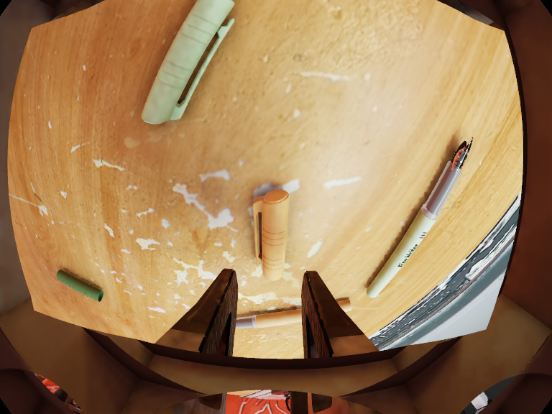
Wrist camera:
- Quick check: width of the orange pen cap at (272, 215)?
- 1.7 cm
- Estimate the distance from the camera to the light green pen at (448, 180).
- 9.7 cm
- What is the distance between the camera and the orange pen cap at (272, 215)?
- 10.6 cm
- Between the dark green pen cap at (93, 290) and the orange pen cap at (272, 215), what's the distance?
- 20.3 cm
